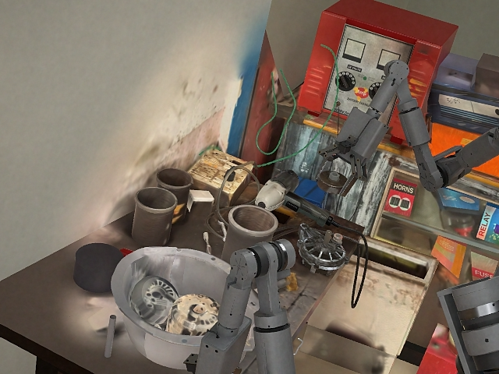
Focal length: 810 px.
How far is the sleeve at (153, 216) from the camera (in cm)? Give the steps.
Real size ≈ 10.0 cm
Endpoints: (134, 215), (173, 218)
Apparent size = √((173 - 134)² + (218 - 215)²) = 39 px
Depth = focal length · real size / apparent size = 810 · 10.0 / 39 = 207.7 cm
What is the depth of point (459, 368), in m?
1.555
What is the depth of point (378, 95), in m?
1.936
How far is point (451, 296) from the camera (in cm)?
113.4
